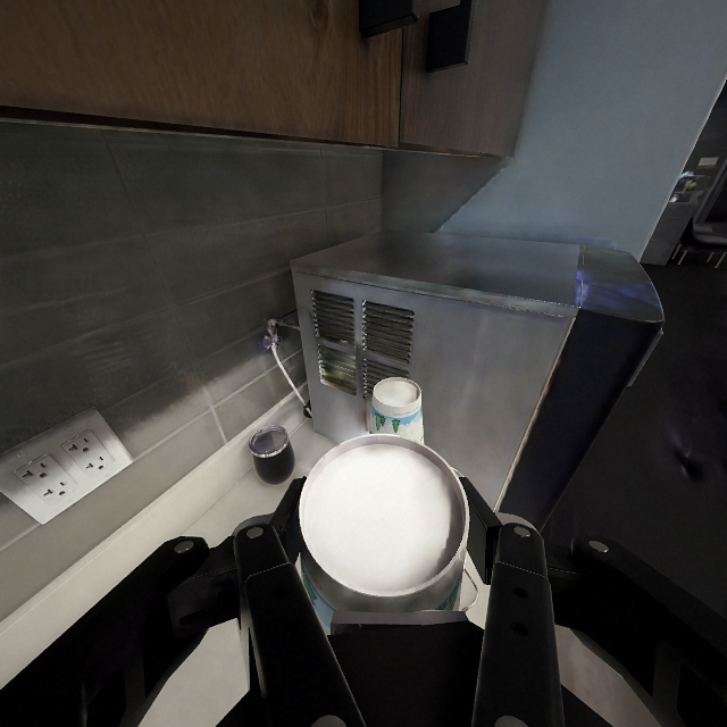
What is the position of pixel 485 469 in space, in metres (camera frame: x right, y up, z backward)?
(0.223, -0.194, -0.537)

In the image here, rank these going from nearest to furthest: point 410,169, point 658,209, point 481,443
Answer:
point 481,443 < point 658,209 < point 410,169

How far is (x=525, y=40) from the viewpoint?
48.9cm

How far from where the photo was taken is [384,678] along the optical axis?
52 mm

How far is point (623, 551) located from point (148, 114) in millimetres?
204

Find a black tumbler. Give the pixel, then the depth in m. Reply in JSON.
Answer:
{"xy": [274, 470], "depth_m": 0.611}

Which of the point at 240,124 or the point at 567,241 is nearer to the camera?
the point at 240,124

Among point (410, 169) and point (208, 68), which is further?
point (410, 169)

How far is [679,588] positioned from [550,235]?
842 mm

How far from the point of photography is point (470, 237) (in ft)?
2.240

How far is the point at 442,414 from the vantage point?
1.731ft

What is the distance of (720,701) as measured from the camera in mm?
61

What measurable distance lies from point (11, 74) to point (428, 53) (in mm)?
289

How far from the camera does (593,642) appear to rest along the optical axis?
78 mm

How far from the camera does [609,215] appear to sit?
2.131 ft

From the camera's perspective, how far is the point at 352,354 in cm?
58.0

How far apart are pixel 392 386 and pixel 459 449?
0.831 ft

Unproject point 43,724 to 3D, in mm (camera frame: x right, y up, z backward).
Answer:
(-48, -54, -44)
